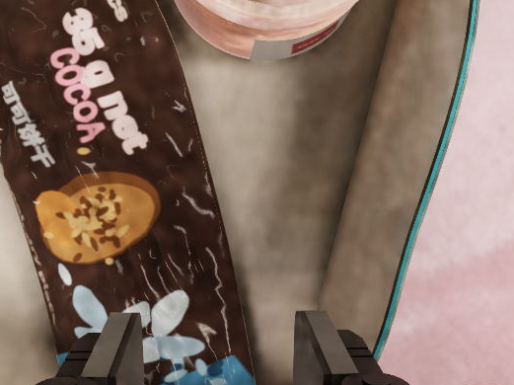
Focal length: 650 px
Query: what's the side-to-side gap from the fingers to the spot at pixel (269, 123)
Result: It's 0.9 in to the right.
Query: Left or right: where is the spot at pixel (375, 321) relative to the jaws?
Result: Right, judging by the image.
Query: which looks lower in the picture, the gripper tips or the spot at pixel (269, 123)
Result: The gripper tips are lower in the picture.
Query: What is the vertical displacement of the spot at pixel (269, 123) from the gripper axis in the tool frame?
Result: Nudge it 1.7 in up.
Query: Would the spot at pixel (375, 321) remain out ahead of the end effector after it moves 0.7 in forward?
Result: yep
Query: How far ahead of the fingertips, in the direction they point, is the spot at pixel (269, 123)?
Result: The spot at pixel (269, 123) is 5.7 in ahead.
